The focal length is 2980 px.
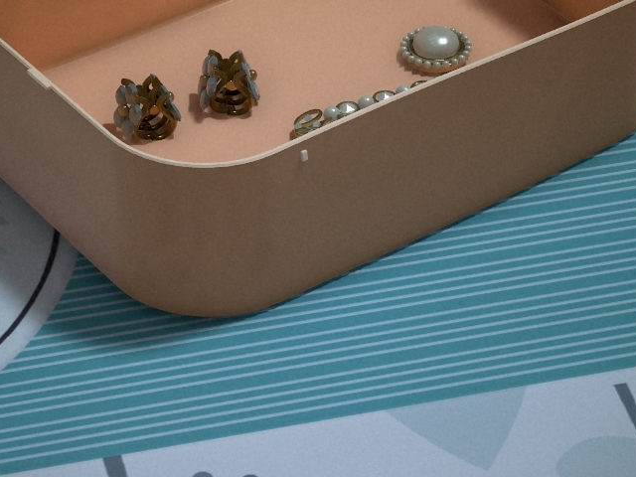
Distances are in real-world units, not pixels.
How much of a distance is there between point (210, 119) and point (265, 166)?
0.096m

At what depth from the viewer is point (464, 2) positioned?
2.953 ft

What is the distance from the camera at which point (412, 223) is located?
31.71 inches

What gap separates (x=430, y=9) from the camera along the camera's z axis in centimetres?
89.7

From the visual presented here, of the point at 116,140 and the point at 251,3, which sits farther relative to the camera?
the point at 251,3

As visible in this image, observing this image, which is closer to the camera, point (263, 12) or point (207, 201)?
point (207, 201)

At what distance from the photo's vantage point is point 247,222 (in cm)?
76.8

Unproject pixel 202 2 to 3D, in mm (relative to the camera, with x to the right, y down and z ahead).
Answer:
(-35, -71, 898)

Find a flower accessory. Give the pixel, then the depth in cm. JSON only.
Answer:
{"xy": [136, 92], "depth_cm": 83.8}

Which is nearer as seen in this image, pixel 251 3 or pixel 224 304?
pixel 224 304

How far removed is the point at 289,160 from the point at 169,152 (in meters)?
0.084

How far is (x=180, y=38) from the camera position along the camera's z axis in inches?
34.94

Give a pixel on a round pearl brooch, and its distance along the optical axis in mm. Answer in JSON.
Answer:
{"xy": [452, 50], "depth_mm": 871}

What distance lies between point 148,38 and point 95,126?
0.122 m

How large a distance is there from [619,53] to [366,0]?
107mm

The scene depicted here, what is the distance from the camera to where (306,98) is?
86.1 cm

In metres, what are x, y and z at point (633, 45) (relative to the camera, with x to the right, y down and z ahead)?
(0.087, -0.054, 0.826)

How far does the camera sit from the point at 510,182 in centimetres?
82.1

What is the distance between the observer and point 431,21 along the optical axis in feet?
2.927
